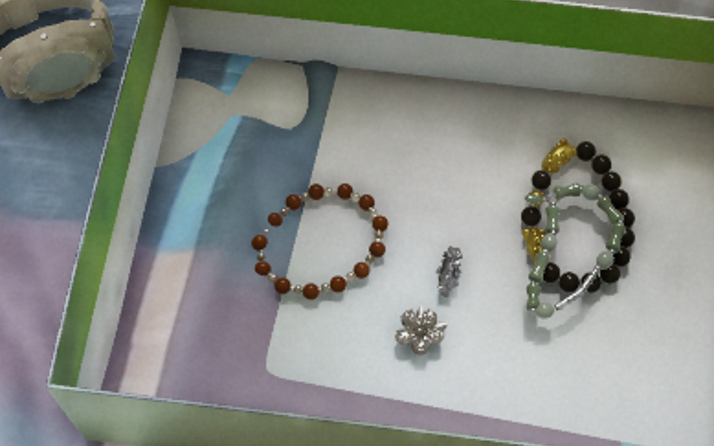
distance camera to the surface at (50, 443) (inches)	24.8
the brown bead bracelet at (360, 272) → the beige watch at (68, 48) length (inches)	6.6
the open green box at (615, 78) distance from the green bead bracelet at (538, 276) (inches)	4.2
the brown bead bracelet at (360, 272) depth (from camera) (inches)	25.9
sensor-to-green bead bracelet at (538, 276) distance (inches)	25.3
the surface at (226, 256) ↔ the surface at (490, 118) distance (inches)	5.5
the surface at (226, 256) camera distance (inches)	26.3
